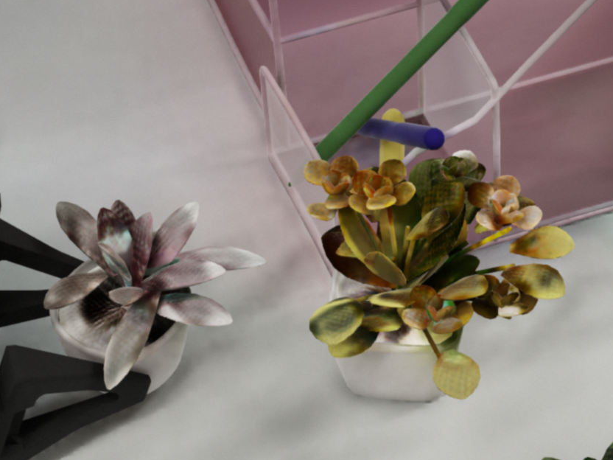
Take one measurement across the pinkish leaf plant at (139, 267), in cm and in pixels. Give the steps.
Real size ≈ 8.9 cm
Edges: (66, 354), (195, 202)
Size in the image = sqrt((195 - 66)^2 + (354 - 202)^2) = 199 px
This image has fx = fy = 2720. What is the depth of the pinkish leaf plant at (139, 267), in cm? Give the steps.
Distance = focal length * real size / size in the image = 2720 * 8.9 / 199 = 121.6 cm
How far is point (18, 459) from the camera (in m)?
1.187
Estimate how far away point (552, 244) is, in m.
1.167
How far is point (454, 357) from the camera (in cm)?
113.0
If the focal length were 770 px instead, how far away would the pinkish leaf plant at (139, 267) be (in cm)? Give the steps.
Distance = focal length * real size / size in the image = 770 * 8.9 / 199 = 34.4 cm
